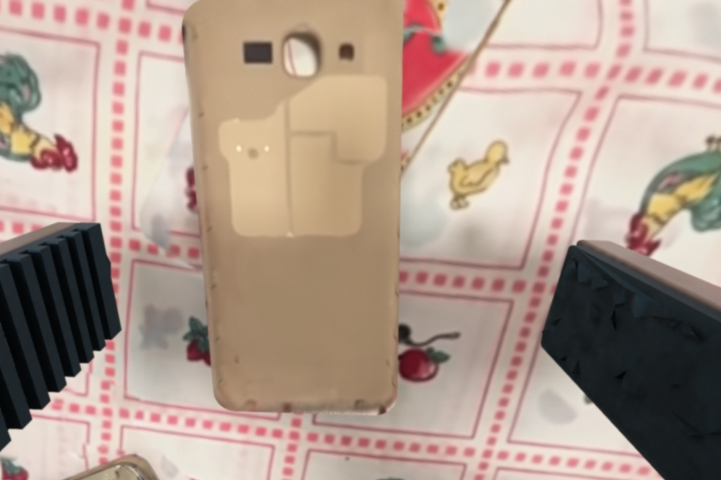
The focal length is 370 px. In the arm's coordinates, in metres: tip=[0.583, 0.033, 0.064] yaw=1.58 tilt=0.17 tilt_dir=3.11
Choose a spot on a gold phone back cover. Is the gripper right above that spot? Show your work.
Gold phone back cover: pixel (324, 258)
Going straight down, the gripper lands at: (325, 239)
Gap right in the image ≈ 0.000 m
Gap up in the image ≈ -0.008 m
Image right, in the arm's axes = (cos(yaw), sin(yaw)) = (cos(1.58), sin(1.58)) = (-0.009, 1.000)
Image up, in the arm's axes = (-sin(yaw), cos(yaw)) = (-1.000, -0.009)
Move = gap right × image right + gap up × image up = 0.000 × (-0.009, 1.000) + (-0.008) × (-1.000, -0.009) = (0.008, 0.000) m
Target = tip + move = (0.583, 0.033) + (0.008, 0.000) = (0.591, 0.033) m
Distance to move = √(0.008² + 0.000²) = 0.008 m
Lined up (within 0.02 m)? 0.008 < 0.02, so yes
